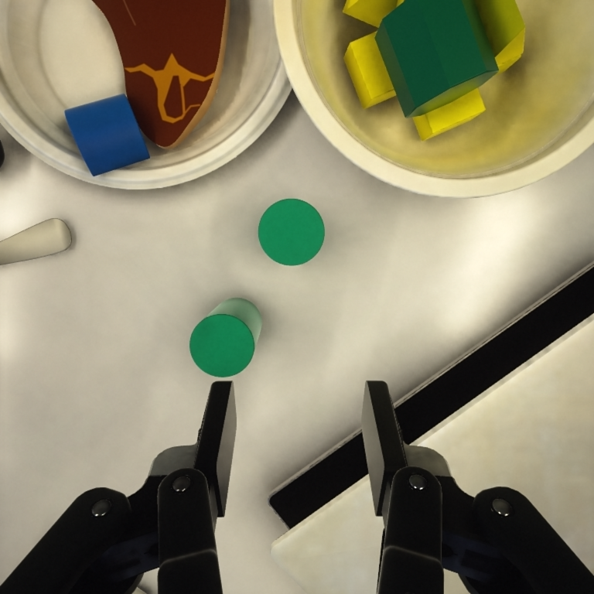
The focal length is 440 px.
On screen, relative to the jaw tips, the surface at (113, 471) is lower.
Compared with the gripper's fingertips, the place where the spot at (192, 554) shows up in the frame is lower.
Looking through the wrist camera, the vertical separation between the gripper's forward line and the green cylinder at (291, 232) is 4.1 cm up.
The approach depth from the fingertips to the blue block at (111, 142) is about 10.0 cm.
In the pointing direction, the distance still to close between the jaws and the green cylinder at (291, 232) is 5.7 cm.
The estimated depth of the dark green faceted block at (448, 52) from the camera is 17.6 cm.
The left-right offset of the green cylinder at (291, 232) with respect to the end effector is 0.4 cm left.
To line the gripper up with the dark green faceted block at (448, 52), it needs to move 5.9 cm right.
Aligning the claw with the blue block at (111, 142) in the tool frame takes 8.9 cm left and 7.0 cm up.
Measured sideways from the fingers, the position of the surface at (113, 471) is 10.9 cm left.
